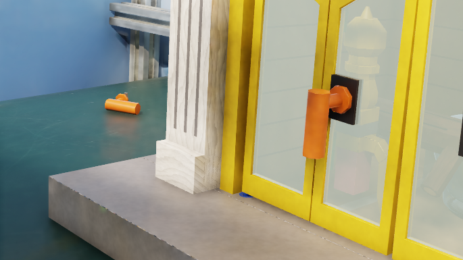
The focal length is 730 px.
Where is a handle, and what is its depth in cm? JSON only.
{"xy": [128, 107], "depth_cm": 78.0}
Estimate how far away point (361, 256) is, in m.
0.401
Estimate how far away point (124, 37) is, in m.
1.010
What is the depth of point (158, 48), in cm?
101.9
